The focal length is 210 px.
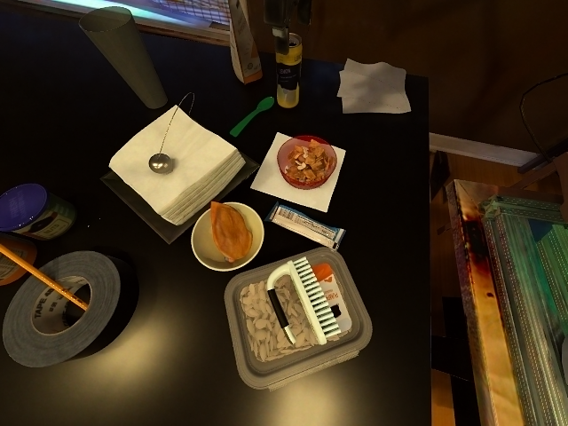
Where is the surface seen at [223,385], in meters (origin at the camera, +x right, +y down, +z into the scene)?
(-0.088, 0.249, 0.302)

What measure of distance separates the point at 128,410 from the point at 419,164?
2.190ft

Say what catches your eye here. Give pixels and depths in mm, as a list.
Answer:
- yellow drink can (289, 89): 488 mm
- tall cup (103, 22): 429 mm
- dark grey disc (44, 312): 313 mm
- red bowl (286, 150): 451 mm

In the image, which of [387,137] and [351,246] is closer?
[351,246]

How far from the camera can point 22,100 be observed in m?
0.56

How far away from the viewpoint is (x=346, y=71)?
59.8 centimetres

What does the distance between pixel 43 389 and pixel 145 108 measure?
580 millimetres

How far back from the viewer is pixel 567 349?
0.24 metres

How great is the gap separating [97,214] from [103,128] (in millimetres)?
246

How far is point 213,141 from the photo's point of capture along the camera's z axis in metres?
0.38

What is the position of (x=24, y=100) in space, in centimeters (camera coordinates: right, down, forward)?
(-69.6, -30.1, 56.1)

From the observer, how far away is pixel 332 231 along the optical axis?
38.8cm

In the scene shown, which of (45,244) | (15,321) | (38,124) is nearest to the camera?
(15,321)

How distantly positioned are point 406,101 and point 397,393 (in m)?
0.62

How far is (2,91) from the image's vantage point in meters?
0.58

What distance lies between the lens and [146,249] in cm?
38.7

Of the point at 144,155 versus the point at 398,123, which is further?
the point at 398,123

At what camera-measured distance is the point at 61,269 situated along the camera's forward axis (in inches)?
12.77
